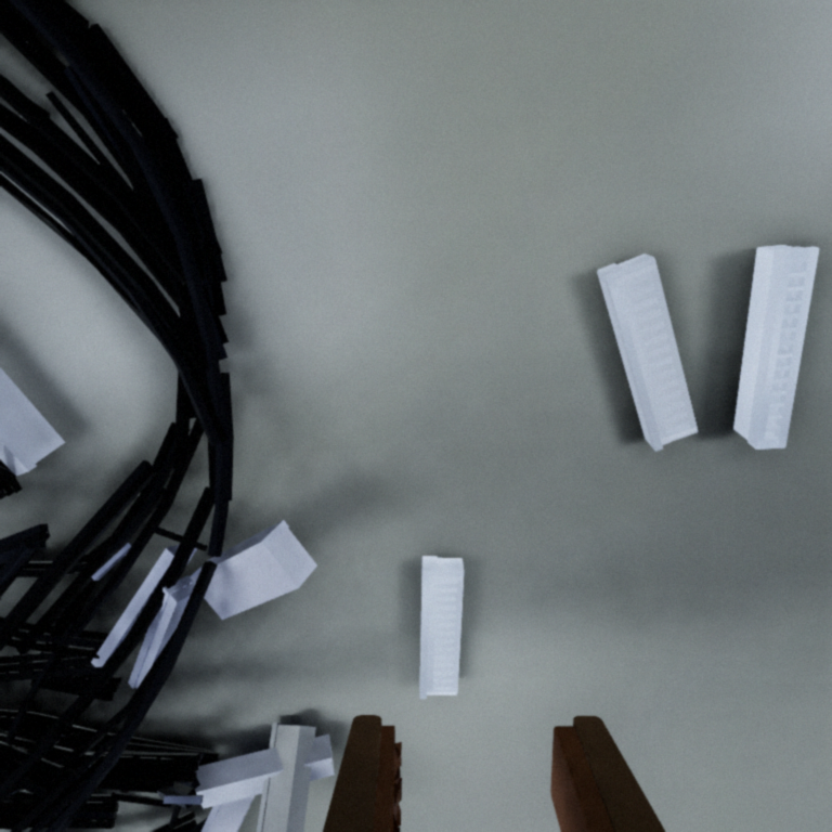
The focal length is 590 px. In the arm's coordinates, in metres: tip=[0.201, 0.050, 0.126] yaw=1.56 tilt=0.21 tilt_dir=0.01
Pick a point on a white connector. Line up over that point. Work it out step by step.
White connector: at (434, 583)
Spot straight below the gripper: (462, 622)
Offset right in the picture ≈ -0.005 m
Offset up in the picture ≈ 0.013 m
Picture right, in the arm's axes = (cos(yaw), sin(yaw)) = (cos(1.56), sin(1.56)) = (0.011, 1.000)
Picture up, in the arm's axes = (-sin(yaw), cos(yaw)) = (-1.000, 0.011)
Move = offset right × picture right + offset up × picture up = -0.005 × (0.011, 1.000) + 0.013 × (-1.000, 0.011) = (-0.013, -0.005) m
New position = tip + move = (0.201, 0.050) + (-0.013, -0.005) = (0.188, 0.045) m
Distance to move = √((-0.013)² + (-0.005)²) = 0.014 m
Lined up to begin with (within 0.02 m)? 0.014 < 0.02, so yes
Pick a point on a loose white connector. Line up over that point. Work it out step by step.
Loose white connector: at (642, 287)
Spot straight below the gripper: (462, 622)
Offset right in the picture ≈ 0.025 m
Offset up in the picture ≈ 0.066 m
Picture right, in the arm's axes = (cos(yaw), sin(yaw)) = (cos(1.56), sin(1.56)) = (0.011, 1.000)
Picture up, in the arm's axes = (-sin(yaw), cos(yaw)) = (-1.000, 0.011)
Move = offset right × picture right + offset up × picture up = 0.025 × (0.011, 1.000) + 0.066 × (-1.000, 0.011) = (-0.066, 0.026) m
New position = tip + move = (0.201, 0.050) + (-0.066, 0.026) = (0.135, 0.076) m
Distance to move = √((-0.066)² + 0.026²) = 0.071 m
Lined up to begin with (within 0.02 m)? 0.071 ≥ 0.02, so no
